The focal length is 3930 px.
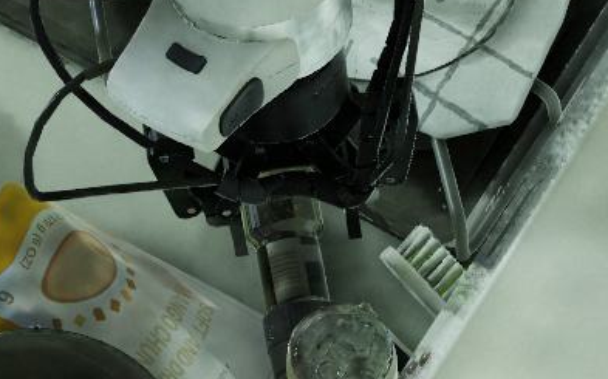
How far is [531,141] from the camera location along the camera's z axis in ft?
7.131

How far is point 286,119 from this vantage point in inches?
76.96

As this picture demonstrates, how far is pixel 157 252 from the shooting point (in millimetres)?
2159

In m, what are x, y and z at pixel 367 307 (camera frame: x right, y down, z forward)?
(0.034, 0.063, 2.122)

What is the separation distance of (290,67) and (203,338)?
0.246 m

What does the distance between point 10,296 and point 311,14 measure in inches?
10.91

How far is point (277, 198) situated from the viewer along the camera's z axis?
2012 mm

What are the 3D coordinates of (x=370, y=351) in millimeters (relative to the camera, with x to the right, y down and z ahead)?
(33, 81, 1971)

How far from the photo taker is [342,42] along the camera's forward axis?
1.932 metres

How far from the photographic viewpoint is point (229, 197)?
2003 mm

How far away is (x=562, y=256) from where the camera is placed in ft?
6.061

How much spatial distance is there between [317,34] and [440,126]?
23.9 cm

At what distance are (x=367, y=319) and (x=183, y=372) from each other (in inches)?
5.56

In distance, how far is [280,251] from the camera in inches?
83.21
